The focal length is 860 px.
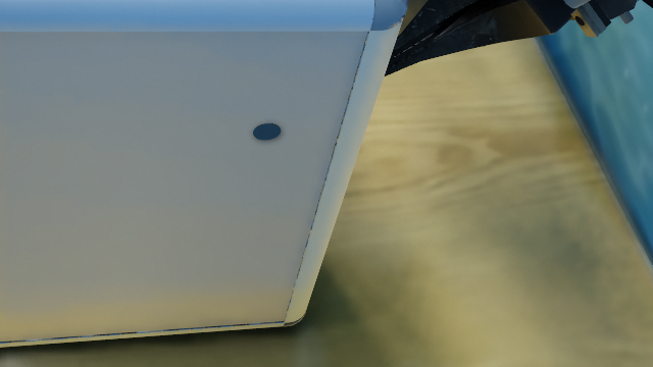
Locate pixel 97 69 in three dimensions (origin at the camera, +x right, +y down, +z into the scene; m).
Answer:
(-0.081, -0.040, 0.305)

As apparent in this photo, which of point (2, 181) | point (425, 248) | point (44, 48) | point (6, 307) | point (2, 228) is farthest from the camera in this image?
point (425, 248)

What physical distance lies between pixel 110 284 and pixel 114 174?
103 millimetres

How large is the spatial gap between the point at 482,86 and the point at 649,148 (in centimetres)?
13.4

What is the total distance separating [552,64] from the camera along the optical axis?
695mm

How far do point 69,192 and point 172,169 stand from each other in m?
0.046

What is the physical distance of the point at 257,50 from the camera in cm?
30.8

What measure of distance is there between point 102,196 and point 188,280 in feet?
0.312

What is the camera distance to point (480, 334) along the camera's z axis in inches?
21.65

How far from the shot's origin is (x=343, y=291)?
0.553 metres

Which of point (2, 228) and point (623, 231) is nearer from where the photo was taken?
point (2, 228)

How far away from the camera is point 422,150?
24.63 inches

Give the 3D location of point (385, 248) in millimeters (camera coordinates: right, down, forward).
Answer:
(39, 43, 575)

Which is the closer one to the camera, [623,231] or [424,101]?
[623,231]

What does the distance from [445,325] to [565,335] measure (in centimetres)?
8.0

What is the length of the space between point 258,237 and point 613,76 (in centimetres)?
34.5

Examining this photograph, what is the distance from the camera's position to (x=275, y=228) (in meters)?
0.420

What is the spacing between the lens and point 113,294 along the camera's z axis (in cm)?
45.4

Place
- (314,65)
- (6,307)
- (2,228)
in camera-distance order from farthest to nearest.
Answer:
(6,307) → (2,228) → (314,65)

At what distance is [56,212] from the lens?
1.246 feet

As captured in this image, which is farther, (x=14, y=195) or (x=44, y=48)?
(x=14, y=195)

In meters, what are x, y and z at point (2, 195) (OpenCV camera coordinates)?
(-0.136, 0.005, 0.362)

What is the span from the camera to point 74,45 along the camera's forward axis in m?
0.293
